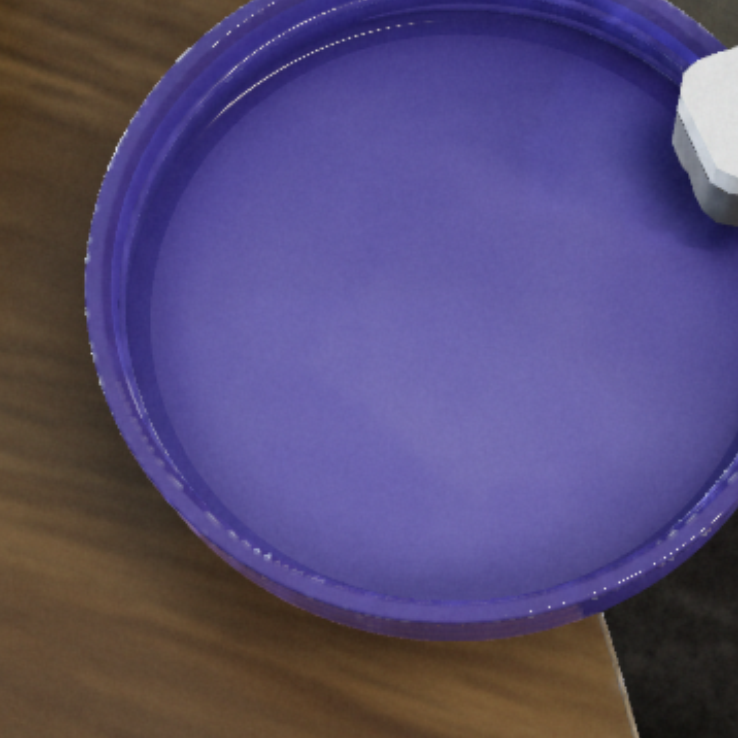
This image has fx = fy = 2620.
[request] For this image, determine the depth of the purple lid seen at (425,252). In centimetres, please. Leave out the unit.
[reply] 35.4
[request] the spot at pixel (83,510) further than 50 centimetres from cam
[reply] no
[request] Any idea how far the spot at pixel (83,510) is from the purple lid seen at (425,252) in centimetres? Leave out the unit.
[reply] 8.0
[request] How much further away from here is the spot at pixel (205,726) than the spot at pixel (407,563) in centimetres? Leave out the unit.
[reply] 5.1
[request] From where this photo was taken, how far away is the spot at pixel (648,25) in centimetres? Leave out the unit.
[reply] 35.2
